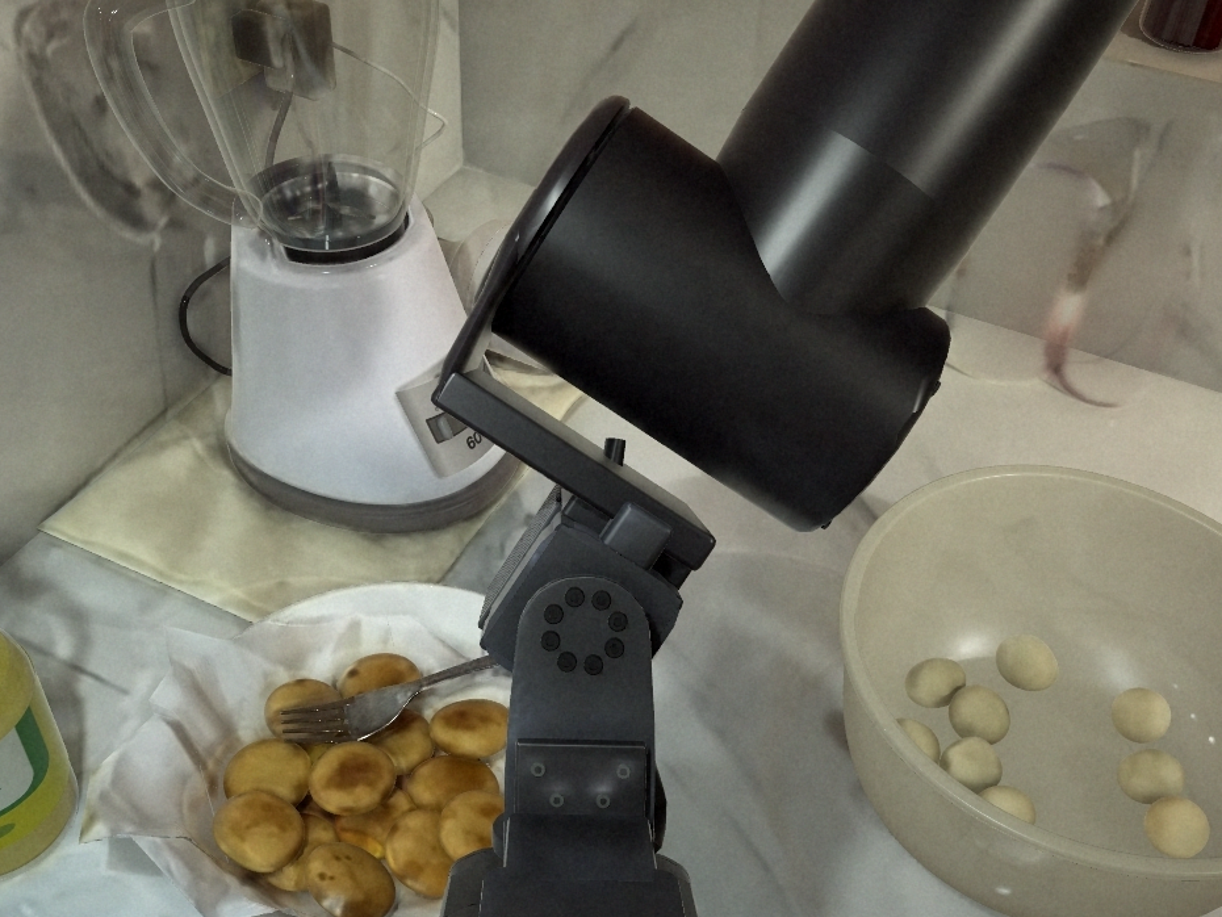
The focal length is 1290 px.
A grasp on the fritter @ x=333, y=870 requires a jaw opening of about 45 millimeters.
